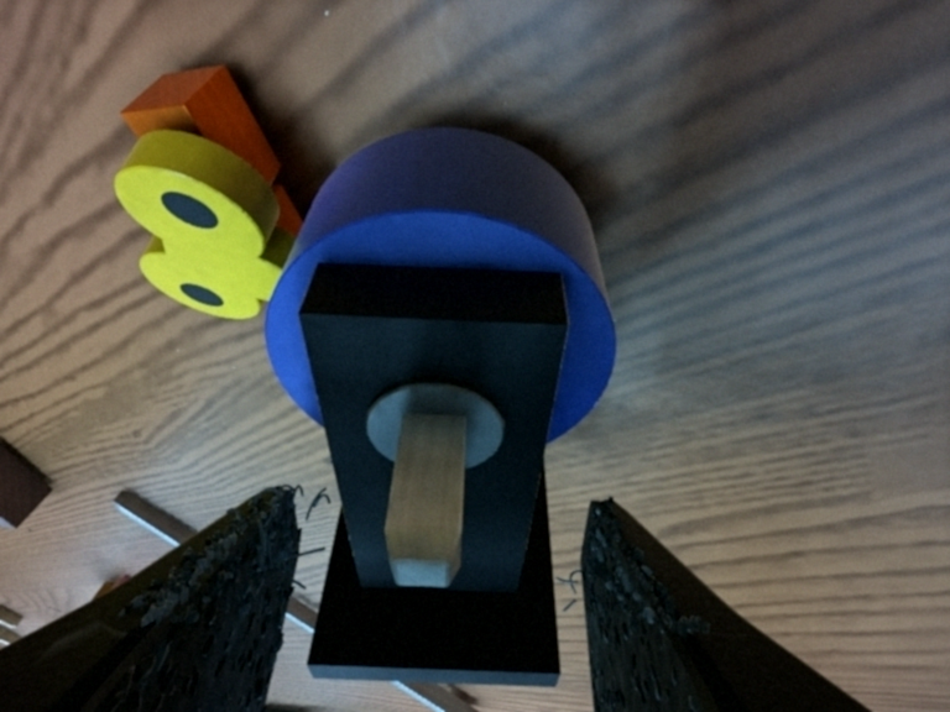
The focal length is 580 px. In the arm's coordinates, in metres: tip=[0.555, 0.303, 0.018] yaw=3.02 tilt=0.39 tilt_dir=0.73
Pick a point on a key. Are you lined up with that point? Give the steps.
Key: at (224, 218)
Spot straight below the gripper: (456, 483)
Error right in the picture: about -0.044 m
Error up in the picture: about 0.037 m
Picture right, in the arm's axes = (cos(yaw), sin(yaw)) = (cos(3.02), sin(3.02)) = (-0.993, 0.121)
Picture up, in the arm's axes = (-sin(yaw), cos(yaw)) = (-0.121, -0.993)
Move = error right * picture right + error up * picture up = -0.044 * (-0.993, 0.121) + 0.037 * (-0.121, -0.993) = (0.039, -0.042) m
New position = tip + move = (0.555, 0.303) + (0.039, -0.042) = (0.594, 0.261) m
Distance to move = sqrt(0.039^2 + (-0.042)^2) = 0.057 m
Lined up (within 0.02 m)? 0.057 >= 0.02, so no
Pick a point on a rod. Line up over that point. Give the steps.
Rod: at (160, 522)
Spot straight below the gripper: (456, 483)
Error right in the picture: about -0.148 m
Error up in the picture: about -0.153 m
Picture right, in the arm's axes = (cos(yaw), sin(yaw)) = (cos(3.02), sin(3.02)) = (-0.993, 0.121)
Picture up, in the arm's axes = (-sin(yaw), cos(yaw)) = (-0.121, -0.993)
Move = error right * picture right + error up * picture up = -0.148 * (-0.993, 0.121) + (-0.153) * (-0.121, -0.993) = (0.165, 0.134) m
New position = tip + move = (0.555, 0.303) + (0.165, 0.134) = (0.720, 0.437) m
Distance to move = sqrt(0.165^2 + 0.134^2) = 0.213 m
Lined up before moving (within 0.02 m)? 0.213 >= 0.02, so no
